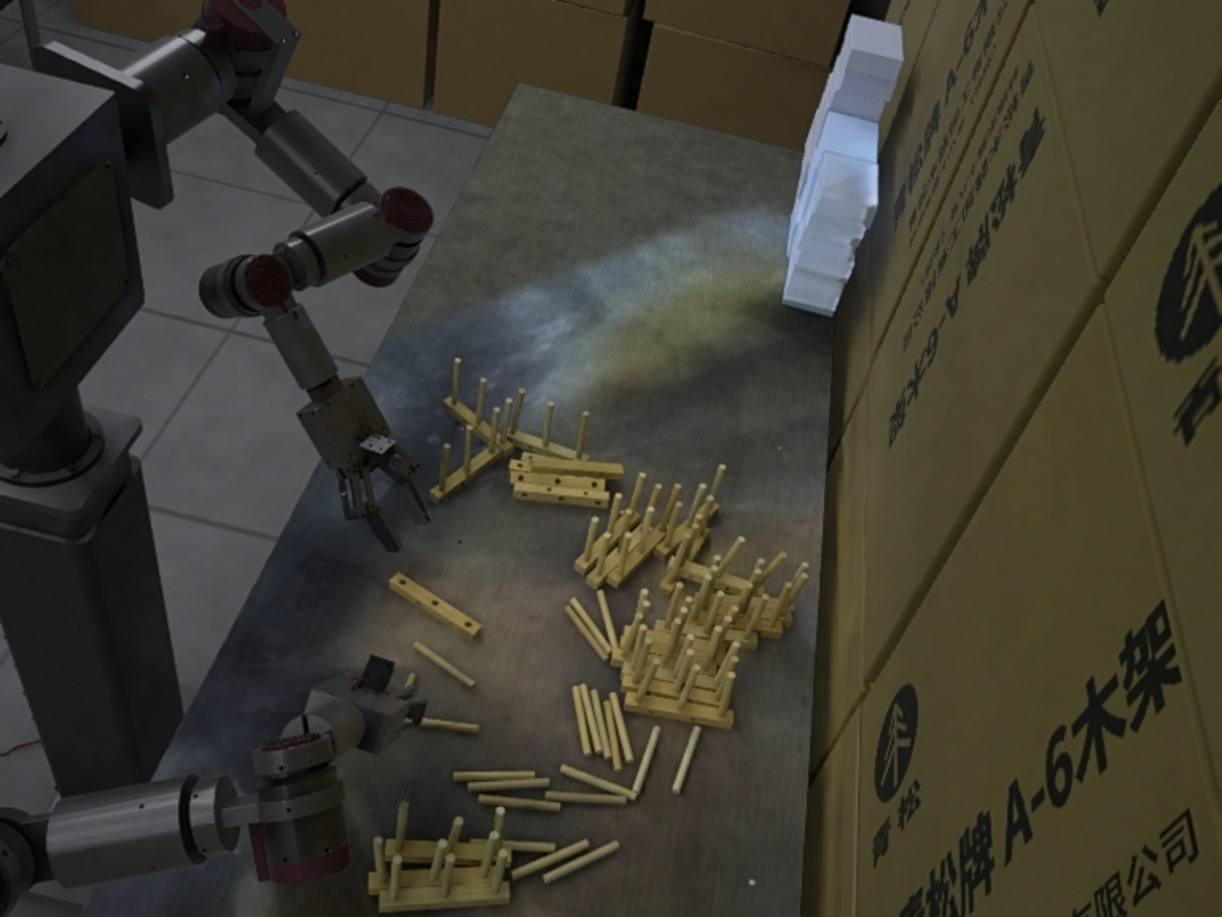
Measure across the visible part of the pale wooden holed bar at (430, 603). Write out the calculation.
Real span ≈ 13.8 cm
Edges: (391, 578), (478, 634)
Apparent span = √((478 − 391)² + (634 − 578)²) = 103 px
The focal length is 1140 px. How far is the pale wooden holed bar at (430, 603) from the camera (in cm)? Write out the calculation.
Depth = focal length × real span / apparent span = 1140 × 13.8 / 103 = 152.7 cm
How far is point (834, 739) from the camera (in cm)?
148.3
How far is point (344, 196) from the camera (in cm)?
149.1
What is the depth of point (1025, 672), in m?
0.91
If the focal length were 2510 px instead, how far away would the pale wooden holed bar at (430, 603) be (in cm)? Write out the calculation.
Depth = focal length × real span / apparent span = 2510 × 13.8 / 103 = 336.3 cm
